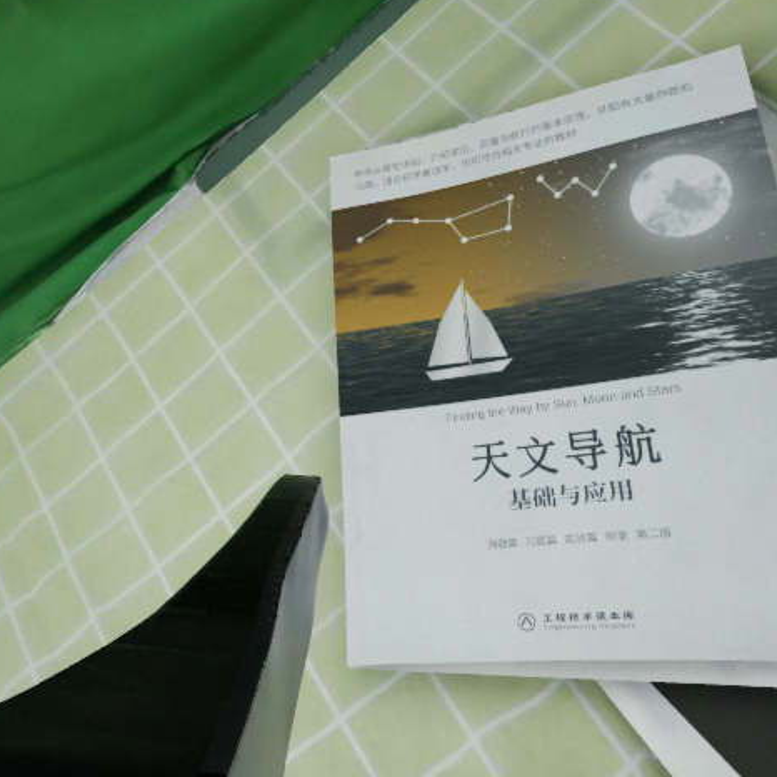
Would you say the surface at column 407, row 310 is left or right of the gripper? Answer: Left
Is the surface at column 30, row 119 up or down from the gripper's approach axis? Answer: Up
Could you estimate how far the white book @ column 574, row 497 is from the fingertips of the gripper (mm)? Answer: 168mm
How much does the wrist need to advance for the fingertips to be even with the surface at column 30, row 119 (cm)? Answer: 30.5cm
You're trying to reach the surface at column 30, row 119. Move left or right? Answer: Left
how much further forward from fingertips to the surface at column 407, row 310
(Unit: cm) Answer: 21.1cm
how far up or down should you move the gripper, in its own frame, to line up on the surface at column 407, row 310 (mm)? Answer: Down 36mm
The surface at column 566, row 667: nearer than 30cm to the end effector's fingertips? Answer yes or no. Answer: Yes
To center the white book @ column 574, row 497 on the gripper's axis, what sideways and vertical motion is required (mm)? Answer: Right 39mm, down 86mm
